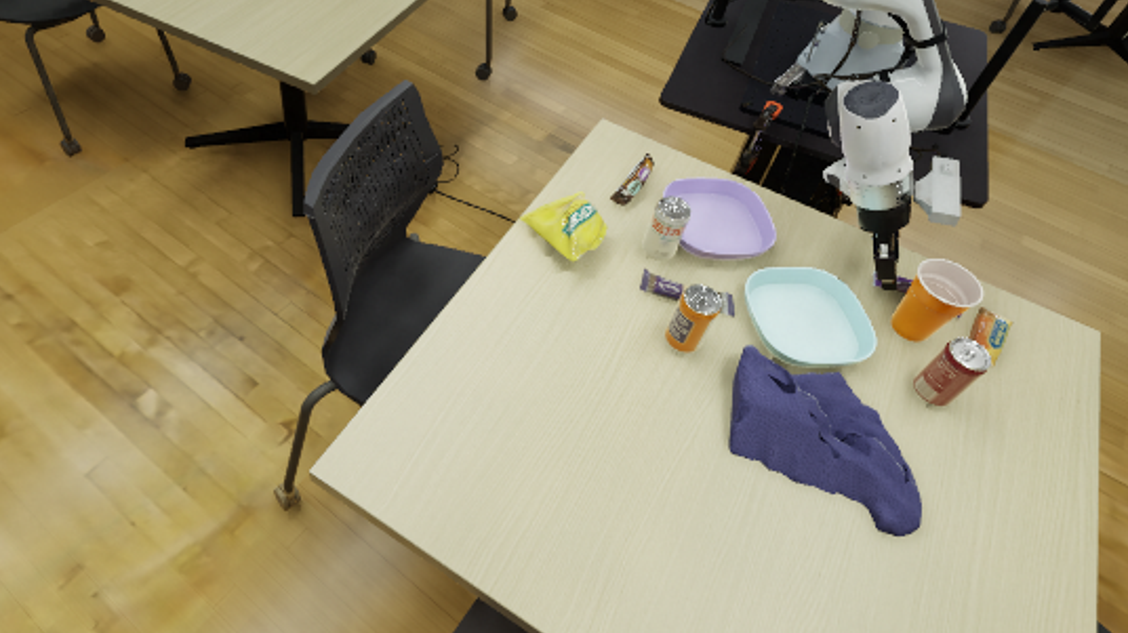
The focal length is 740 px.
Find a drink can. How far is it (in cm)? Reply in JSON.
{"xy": [674, 209], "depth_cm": 118.5}
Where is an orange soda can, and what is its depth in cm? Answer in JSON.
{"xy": [680, 333], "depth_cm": 108.9}
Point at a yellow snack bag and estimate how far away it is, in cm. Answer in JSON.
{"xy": [581, 228], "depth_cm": 119.6}
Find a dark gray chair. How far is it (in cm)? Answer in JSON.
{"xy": [369, 318], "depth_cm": 148.2}
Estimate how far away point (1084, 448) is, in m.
1.058
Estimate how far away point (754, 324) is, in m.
1.146
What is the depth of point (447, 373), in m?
1.069
